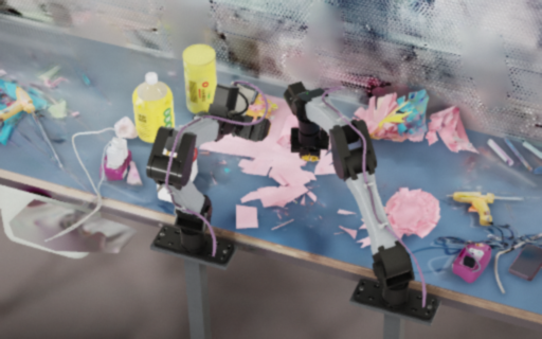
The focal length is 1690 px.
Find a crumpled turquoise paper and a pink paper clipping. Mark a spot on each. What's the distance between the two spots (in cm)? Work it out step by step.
Crumpled turquoise paper: at (410, 129), depth ≈ 450.2 cm
Pink paper clipping: at (285, 194), depth ≈ 443.3 cm
Gap in the image plane ≈ 37.5 cm
Depth gap = 450.2 - 443.3 = 6.9 cm
Total distance = √(gap in the image plane² + depth gap²) = √(37.5² + 6.9²) = 38.1 cm
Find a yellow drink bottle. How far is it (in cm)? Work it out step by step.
Pixel: (148, 96)
Edges: (134, 113), (173, 109)
Span in the image = √((173 - 134)² + (113 - 109)²) = 39 px
Real span ≈ 10.5 cm
Depth = focal length × real span / span in the image = 1690 × 10.5 / 39 = 455.0 cm
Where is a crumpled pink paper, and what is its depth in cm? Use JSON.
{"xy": [449, 120], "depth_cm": 452.2}
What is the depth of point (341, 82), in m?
4.684
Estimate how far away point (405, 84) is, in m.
4.603
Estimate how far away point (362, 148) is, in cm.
410.8
